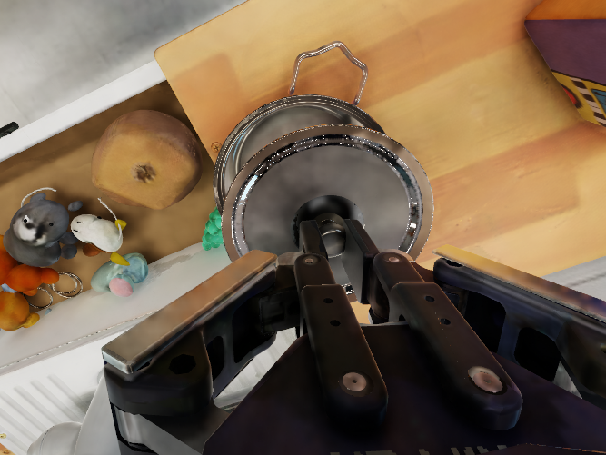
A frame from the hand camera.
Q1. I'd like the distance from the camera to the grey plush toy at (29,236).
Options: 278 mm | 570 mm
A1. 278 mm

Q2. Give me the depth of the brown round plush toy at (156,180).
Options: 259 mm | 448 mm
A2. 259 mm

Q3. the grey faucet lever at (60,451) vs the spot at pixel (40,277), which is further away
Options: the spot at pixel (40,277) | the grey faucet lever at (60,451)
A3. the spot at pixel (40,277)

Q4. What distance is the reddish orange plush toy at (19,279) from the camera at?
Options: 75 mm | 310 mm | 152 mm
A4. 310 mm

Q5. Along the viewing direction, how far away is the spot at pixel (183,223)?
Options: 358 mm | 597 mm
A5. 358 mm

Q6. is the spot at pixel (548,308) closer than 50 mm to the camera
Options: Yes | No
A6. No

